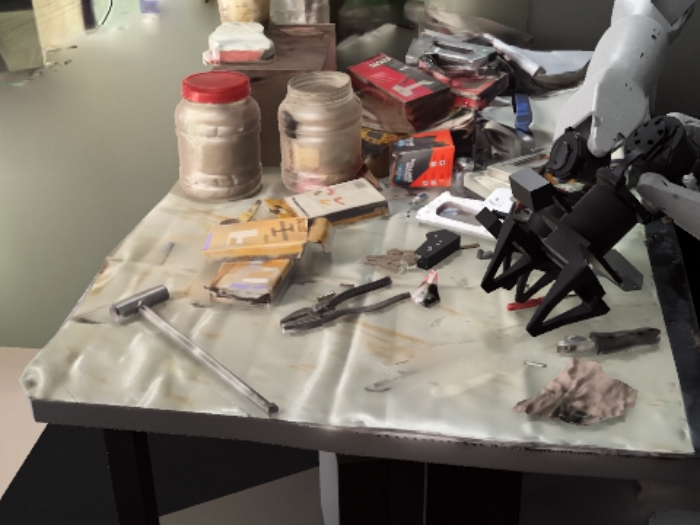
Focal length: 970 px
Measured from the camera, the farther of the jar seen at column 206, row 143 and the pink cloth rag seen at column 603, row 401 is the jar.
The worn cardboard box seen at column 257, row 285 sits 1.46 m from the camera.
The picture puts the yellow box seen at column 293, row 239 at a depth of 1.53 m.
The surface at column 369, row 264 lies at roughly 1.56 m from the camera.
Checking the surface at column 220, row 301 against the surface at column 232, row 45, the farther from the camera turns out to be the surface at column 232, row 45.
